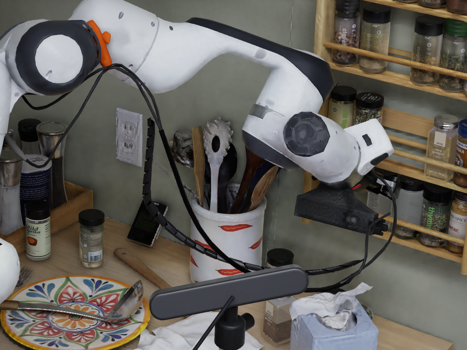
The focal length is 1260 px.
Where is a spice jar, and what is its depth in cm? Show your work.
Location: (95, 255)
Edges: (79, 245), (103, 245)
Span in pixels = 103 − 79 = 24 px
Real span ≈ 4.7 cm
Depth = focal length × real span ÷ span in pixels = 1260 × 4.7 ÷ 24 = 246.8 cm
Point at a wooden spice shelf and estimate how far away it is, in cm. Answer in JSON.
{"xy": [446, 255], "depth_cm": 214.0}
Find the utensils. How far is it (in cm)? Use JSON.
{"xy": [210, 127], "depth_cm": 238.3}
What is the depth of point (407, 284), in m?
2.286
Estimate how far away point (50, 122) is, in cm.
259.0
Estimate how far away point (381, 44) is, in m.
2.074
